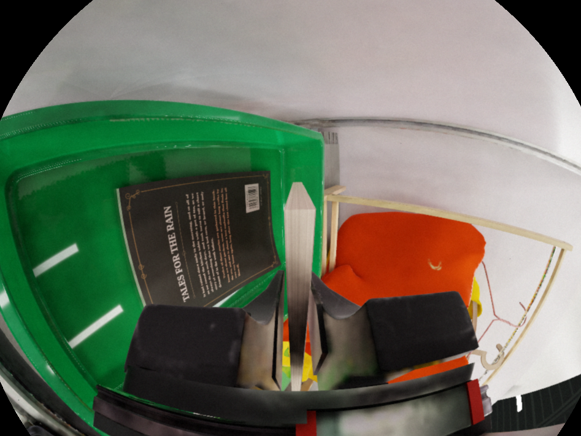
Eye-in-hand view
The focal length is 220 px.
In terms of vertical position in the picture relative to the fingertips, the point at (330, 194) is further up.
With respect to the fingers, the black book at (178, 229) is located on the left.
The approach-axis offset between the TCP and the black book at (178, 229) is 5.6 centimeters.
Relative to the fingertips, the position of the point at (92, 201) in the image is higher.
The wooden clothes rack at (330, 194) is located 36.4 centimeters from the end effector's fingertips.
